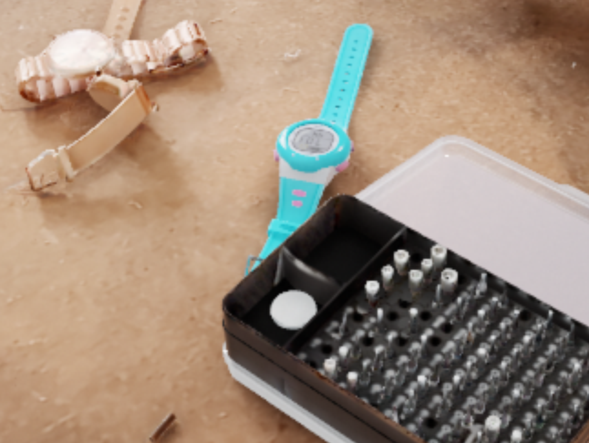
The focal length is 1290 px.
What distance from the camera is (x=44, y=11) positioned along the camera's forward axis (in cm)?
79.9

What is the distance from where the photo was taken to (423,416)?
53.5cm

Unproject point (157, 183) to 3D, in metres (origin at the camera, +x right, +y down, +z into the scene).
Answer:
(-0.074, -0.021, 0.692)

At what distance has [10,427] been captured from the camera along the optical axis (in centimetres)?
59.2

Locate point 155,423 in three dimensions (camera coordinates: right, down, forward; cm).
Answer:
(-6.3, 9.2, 58.9)

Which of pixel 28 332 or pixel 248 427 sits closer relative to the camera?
pixel 248 427

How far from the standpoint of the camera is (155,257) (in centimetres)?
65.6

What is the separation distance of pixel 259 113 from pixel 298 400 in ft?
0.689

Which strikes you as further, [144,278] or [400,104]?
[400,104]

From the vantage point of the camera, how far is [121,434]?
0.586m

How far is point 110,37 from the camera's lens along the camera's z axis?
0.749m

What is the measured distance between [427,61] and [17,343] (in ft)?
0.946

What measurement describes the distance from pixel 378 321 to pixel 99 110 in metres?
0.251

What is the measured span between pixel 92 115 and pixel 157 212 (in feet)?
0.291

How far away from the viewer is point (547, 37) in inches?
29.72

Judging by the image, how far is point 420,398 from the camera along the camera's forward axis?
541 millimetres
